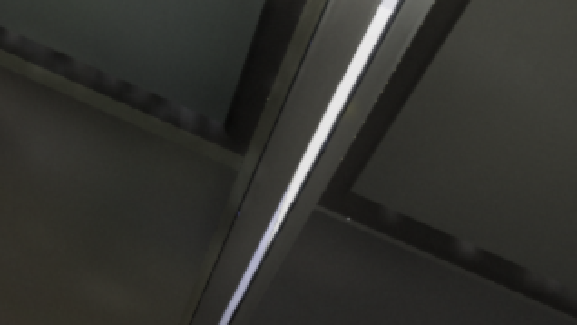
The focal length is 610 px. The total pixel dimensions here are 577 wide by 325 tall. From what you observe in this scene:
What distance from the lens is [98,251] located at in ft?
2.38

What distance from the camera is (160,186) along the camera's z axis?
2.024 feet

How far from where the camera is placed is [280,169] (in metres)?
0.56

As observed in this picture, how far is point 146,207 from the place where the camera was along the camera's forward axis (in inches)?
25.45

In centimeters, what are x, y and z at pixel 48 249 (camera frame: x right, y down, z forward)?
(-31.2, 11.3, 75.7)

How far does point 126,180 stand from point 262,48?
0.23m

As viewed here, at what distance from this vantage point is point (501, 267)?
563 millimetres

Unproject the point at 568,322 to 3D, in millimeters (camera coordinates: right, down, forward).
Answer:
(254, 147, 580)

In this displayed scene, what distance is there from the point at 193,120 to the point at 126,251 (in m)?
0.24

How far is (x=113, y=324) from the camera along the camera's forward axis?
0.84 meters

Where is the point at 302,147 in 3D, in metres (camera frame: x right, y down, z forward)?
(0.010, -0.012, 0.533)

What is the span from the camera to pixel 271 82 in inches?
19.59

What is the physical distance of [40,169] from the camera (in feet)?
2.14

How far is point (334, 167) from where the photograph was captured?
1.734 feet
